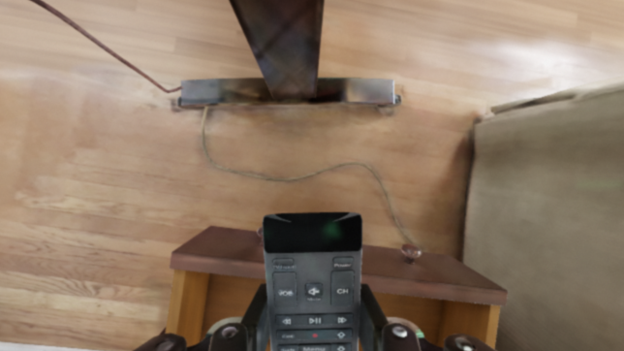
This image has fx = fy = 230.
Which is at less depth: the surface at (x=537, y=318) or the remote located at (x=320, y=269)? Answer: the remote located at (x=320, y=269)
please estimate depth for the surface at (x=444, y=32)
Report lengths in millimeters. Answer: approx. 760mm
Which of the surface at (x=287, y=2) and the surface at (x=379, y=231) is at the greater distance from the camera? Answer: the surface at (x=379, y=231)
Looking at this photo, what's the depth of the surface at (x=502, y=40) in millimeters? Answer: approx. 772mm
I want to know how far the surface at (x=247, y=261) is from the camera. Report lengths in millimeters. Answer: approx. 240mm
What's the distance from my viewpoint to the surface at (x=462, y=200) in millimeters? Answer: approx. 797mm
